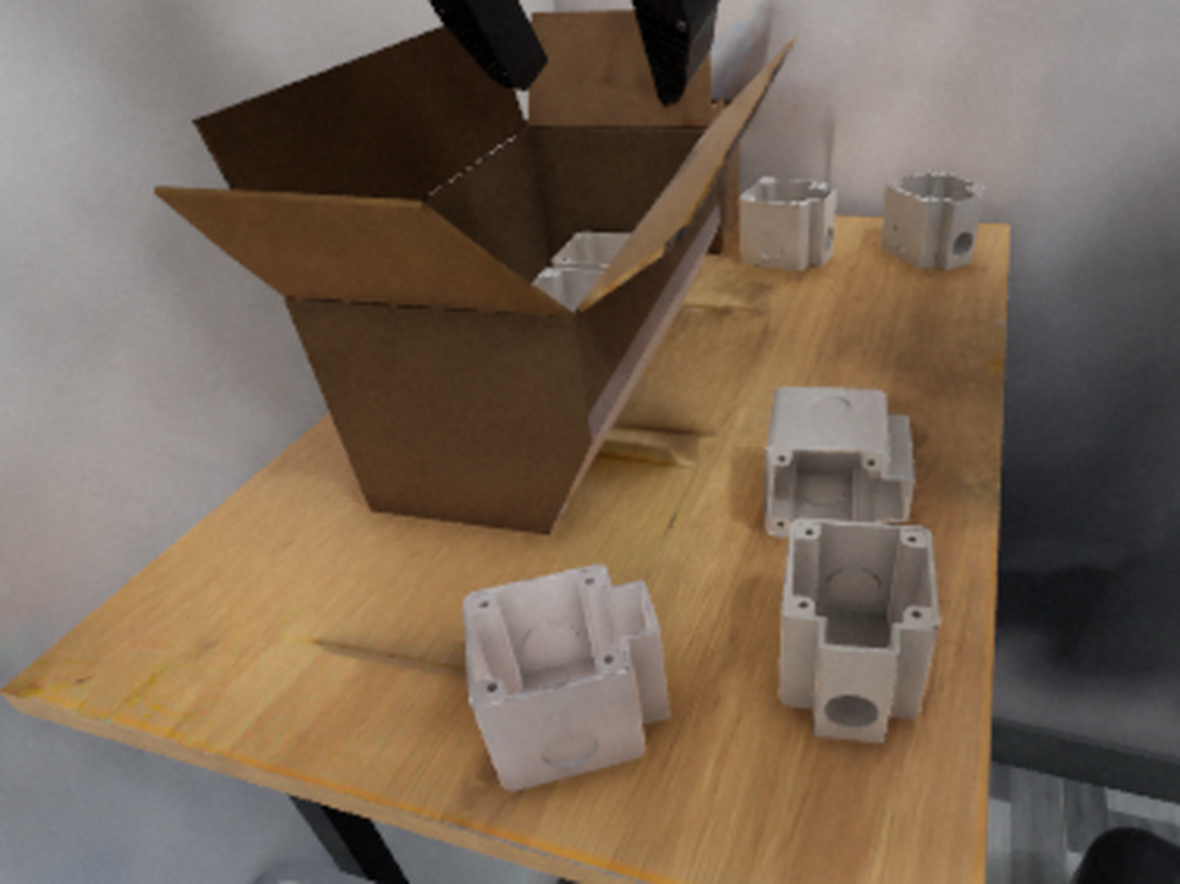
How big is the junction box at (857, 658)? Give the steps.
Physical size ≈ 8.5 cm
Endpoints: (852, 738), (866, 522)
Size in pixels = √((866 − 852)² + (738 − 522)²) = 216 px
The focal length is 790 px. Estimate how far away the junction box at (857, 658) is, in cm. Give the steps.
Distance = focal length × physical size / size in pixels = 790 × 8.5 / 216 = 31.1 cm
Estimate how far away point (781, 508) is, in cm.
39.7
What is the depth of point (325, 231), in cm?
28.7
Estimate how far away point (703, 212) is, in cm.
51.6
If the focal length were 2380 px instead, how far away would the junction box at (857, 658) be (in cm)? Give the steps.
Distance = focal length × physical size / size in pixels = 2380 × 8.5 / 216 = 93.7 cm
